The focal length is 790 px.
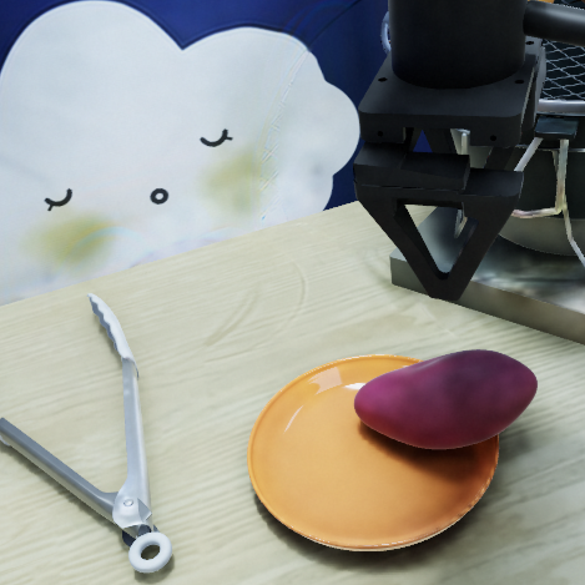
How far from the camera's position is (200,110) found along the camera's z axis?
0.648 metres

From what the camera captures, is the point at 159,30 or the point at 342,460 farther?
the point at 159,30

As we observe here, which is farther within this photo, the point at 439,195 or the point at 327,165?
the point at 327,165

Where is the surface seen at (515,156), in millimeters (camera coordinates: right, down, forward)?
(142, -86, 503)

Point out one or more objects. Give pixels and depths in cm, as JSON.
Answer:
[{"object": "purple sweet potato", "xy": [412, 412], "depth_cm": 45.4}, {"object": "round wire grill", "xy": [559, 106], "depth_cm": 43.2}]

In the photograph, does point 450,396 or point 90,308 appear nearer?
point 450,396

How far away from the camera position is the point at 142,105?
2.045 ft

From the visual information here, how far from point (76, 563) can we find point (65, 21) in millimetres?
365

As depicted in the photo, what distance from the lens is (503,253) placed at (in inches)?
23.16

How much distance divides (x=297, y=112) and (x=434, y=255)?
17.9cm

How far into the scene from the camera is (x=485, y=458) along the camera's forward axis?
0.460m

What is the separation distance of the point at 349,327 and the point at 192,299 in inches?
5.42

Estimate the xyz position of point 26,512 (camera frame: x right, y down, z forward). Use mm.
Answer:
(-166, 137, 497)

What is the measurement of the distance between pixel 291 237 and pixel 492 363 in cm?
29.5

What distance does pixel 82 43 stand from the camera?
0.579m

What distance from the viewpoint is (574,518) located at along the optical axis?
1.423ft

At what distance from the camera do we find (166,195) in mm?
680

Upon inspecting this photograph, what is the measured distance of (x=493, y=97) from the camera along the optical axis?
31.3 centimetres
